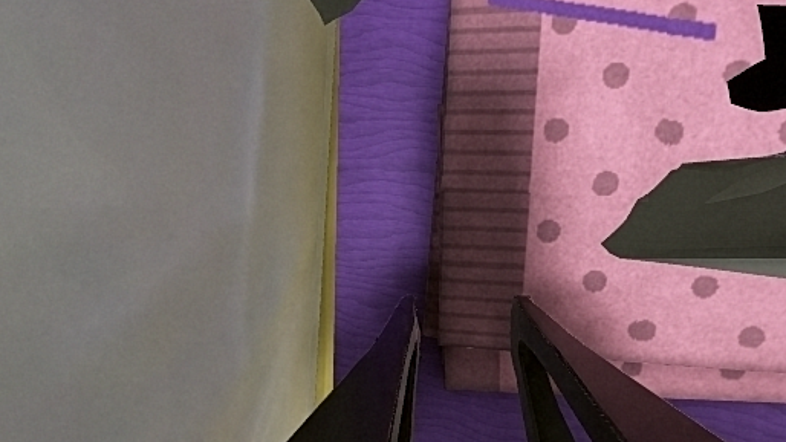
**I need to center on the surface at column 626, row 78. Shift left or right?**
right

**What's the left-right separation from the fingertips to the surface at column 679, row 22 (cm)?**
6.9 centimetres right

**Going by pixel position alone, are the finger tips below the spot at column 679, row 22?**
yes

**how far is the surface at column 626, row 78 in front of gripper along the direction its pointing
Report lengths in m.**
about 0.045 metres

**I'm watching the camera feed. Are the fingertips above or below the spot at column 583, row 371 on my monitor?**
above

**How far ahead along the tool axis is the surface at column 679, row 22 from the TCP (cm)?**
about 5.1 centimetres

